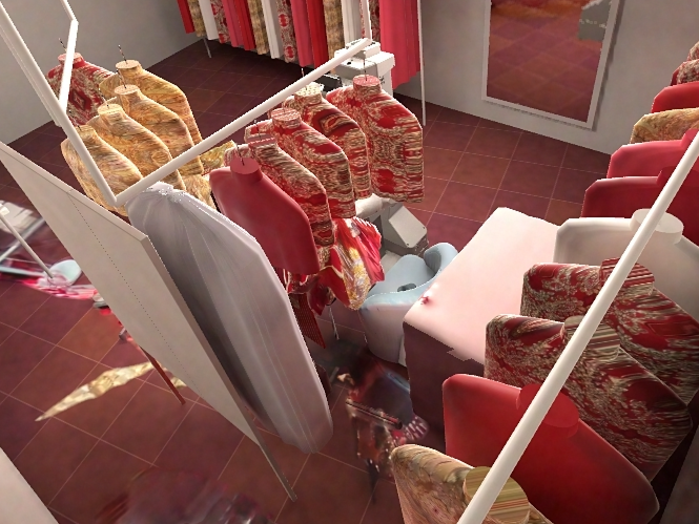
Q1. Tell me how far into the scene the plain red garment at pixel x=238, y=186 sits, measured from the camera. Answer in inches. Answer in JSON.
A1. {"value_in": 64}

Q2. From the camera, how far is the multicolour embroidered garment at pixel x=344, y=296 (inches)? Answer in JSON.
A2. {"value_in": 98}

Q3. Estimate the real-world distance between the plain red garment at pixel x=238, y=186 and the multicolour embroidered garment at pixel x=344, y=296. Answer in inches. Answer in JSON.
A3. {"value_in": 39}

Q4. Give me the range from the camera to the spot at pixel x=608, y=284. Answer in inches. Answer in JSON.
A4. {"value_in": 40}

Q5. How do the spot at pixel x=150, y=75 and the spot at pixel x=669, y=412 compare, which is closer to the camera? Answer in JSON.
A5. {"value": "spot at pixel x=669, y=412"}

